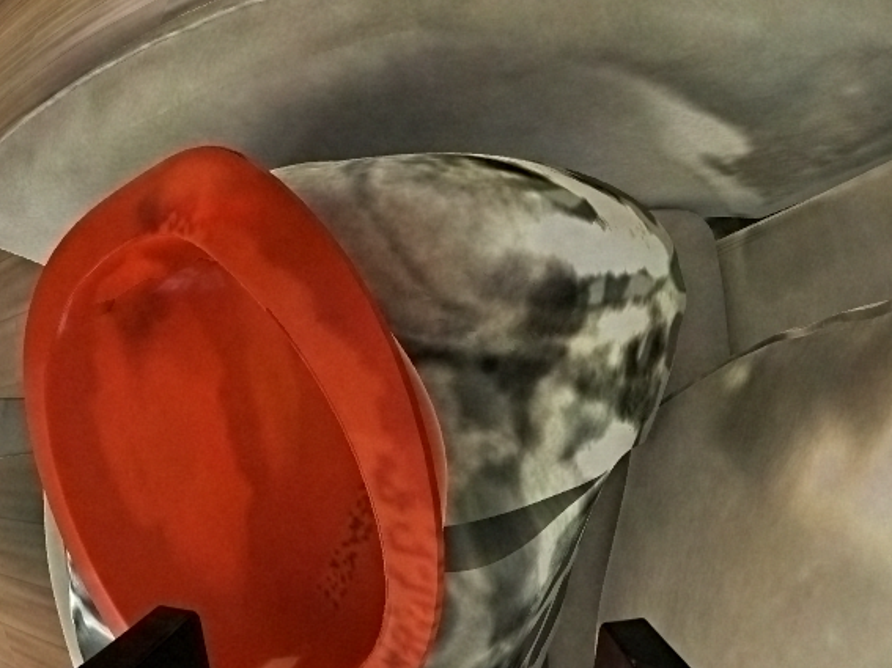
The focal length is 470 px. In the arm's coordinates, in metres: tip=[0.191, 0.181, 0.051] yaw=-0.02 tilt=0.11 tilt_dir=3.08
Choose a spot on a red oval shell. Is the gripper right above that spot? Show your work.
Red oval shell: at (301, 414)
Going straight down, the gripper lands at: (426, 576)
Offset right in the picture ≈ -0.076 m
Offset up in the picture ≈ 0.033 m
Picture right, in the arm's axes = (cos(yaw), sin(yaw)) = (cos(-0.02), sin(-0.02)) = (1.000, -0.020)
Picture up, in the arm's axes = (-sin(yaw), cos(yaw)) = (0.020, 1.000)
Move = offset right × picture right + offset up × picture up = -0.076 × (1.000, -0.020) + 0.033 × (0.020, 1.000) = (-0.075, 0.035) m
New position = tip + move = (0.191, 0.181) + (-0.075, 0.035) = (0.116, 0.216) m
Distance to move = √((-0.075)² + 0.035²) = 0.083 m
Lined up (within 0.02 m)? 0.083 ≥ 0.02, so no
